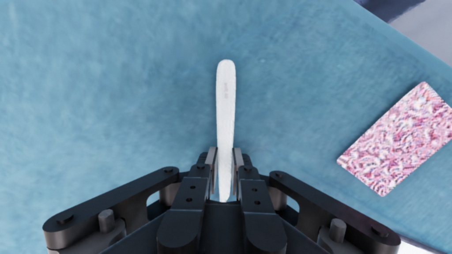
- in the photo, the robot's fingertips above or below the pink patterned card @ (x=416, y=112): below
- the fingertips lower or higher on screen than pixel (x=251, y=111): lower
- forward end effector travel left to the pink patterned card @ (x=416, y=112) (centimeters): 0.6
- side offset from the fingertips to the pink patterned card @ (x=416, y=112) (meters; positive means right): +0.153
